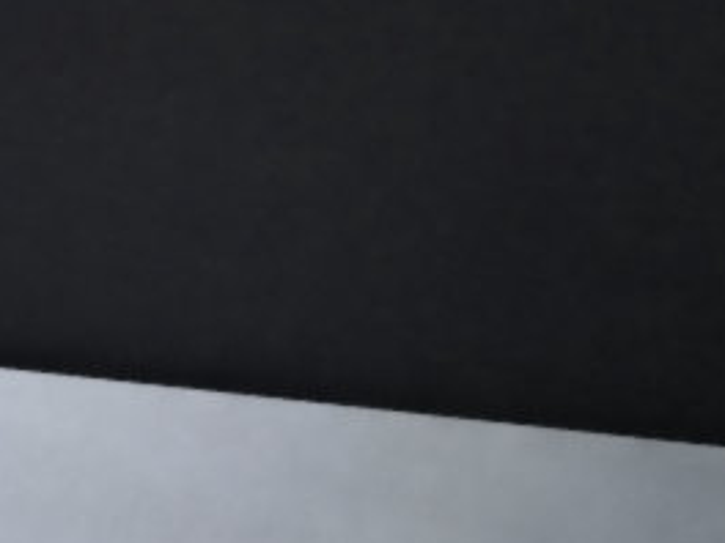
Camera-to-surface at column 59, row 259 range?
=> 188 millimetres
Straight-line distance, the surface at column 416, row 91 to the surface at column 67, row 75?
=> 46 millimetres
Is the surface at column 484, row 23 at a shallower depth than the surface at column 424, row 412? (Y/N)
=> N
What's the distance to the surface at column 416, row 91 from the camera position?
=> 200 millimetres
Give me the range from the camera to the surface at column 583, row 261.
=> 187 millimetres
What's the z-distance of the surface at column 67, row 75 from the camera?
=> 202 millimetres
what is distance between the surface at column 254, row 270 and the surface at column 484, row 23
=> 49 millimetres
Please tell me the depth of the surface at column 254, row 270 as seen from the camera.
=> 187 millimetres
